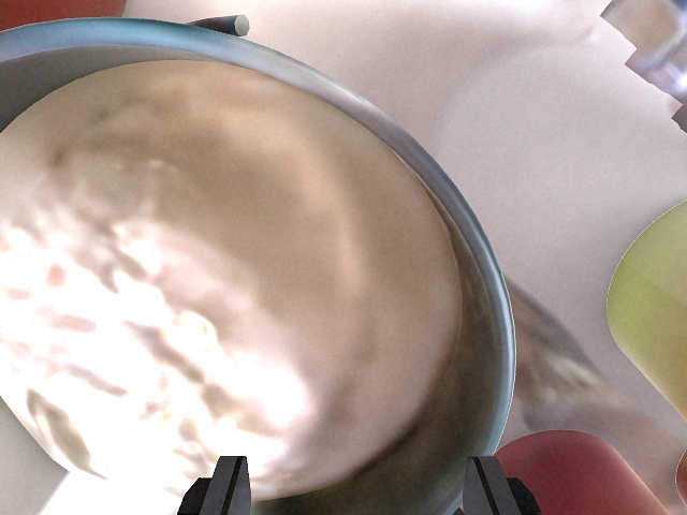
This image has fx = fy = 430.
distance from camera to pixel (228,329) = 234 millimeters
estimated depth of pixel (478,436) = 214 millimeters
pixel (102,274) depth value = 228 millimeters
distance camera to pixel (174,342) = 237 millimeters
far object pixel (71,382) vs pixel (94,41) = Pixel (71,382)
